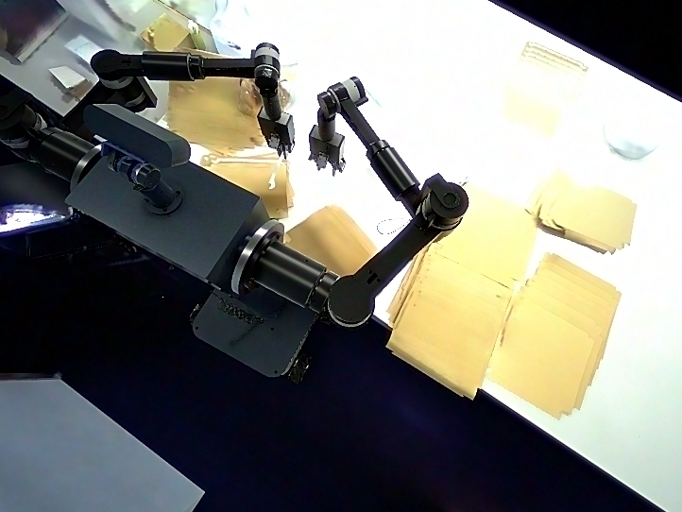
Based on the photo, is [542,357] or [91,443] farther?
[91,443]

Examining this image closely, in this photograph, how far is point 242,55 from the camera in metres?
1.514

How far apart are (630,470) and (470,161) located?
1136mm

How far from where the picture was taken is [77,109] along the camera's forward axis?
0.936 m

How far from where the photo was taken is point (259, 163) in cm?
139.3

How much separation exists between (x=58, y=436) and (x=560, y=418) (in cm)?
180.4

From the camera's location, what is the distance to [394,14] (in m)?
1.613

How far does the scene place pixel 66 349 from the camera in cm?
200.3

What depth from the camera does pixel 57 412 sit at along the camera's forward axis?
5.520 feet

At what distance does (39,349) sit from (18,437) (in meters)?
0.744

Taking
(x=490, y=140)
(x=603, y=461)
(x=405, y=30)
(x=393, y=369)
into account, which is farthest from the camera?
(x=393, y=369)

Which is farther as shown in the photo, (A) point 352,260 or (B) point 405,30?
(B) point 405,30

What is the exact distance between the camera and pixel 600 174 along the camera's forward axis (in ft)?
4.641

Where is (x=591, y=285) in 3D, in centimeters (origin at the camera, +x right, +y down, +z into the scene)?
(89.6, 10.0, 129.3)

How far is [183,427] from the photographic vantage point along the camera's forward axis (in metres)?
1.912

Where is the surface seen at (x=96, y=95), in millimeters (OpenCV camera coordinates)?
(-600, -402, 951)

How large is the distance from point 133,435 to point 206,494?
0.443 metres

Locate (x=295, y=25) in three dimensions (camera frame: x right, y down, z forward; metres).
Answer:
(-0.181, -0.945, 1.500)

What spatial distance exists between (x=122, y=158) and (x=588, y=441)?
4.749 feet

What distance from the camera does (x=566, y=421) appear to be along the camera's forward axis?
3.868 ft

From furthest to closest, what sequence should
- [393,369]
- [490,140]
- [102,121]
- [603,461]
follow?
1. [393,369]
2. [490,140]
3. [603,461]
4. [102,121]

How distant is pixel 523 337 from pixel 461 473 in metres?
1.001

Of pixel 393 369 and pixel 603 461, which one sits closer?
pixel 603 461
